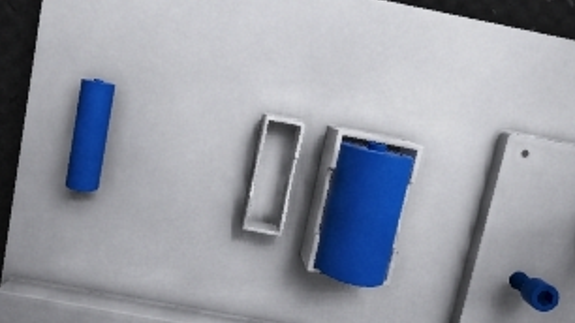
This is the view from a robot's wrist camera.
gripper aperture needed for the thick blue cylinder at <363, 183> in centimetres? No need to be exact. 3
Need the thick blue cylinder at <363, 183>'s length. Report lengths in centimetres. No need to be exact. 6
